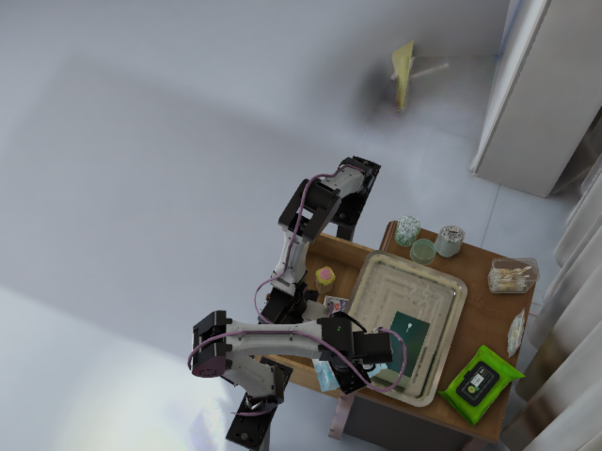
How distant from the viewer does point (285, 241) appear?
1918 mm

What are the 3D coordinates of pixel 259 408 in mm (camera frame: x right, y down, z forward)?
(-91, 399, 1863)

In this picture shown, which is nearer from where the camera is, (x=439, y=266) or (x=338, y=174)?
(x=338, y=174)

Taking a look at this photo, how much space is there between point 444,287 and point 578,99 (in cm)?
73.6

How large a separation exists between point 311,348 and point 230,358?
0.505ft

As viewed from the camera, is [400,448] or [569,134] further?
[569,134]

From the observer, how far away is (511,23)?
2.988 m

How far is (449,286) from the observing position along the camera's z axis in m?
2.133

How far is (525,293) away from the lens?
2143 mm

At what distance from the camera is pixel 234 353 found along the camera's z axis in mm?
1582

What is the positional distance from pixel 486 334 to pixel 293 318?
1.575 feet

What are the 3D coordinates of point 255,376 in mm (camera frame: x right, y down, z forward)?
(-94, 310, 1757)

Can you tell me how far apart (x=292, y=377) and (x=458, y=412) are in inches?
18.15

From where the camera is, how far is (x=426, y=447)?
7.411 ft

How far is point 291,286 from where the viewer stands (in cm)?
201.3

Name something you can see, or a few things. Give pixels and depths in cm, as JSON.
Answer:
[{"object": "clear rectangular container", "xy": [509, 266], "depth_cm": 208.4}, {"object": "green round container", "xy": [419, 251], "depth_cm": 215.3}, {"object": "bright green wipes packet", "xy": [467, 396], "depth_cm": 196.2}]

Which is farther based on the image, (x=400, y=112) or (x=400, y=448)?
(x=400, y=112)

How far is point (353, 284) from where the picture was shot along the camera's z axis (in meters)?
2.397
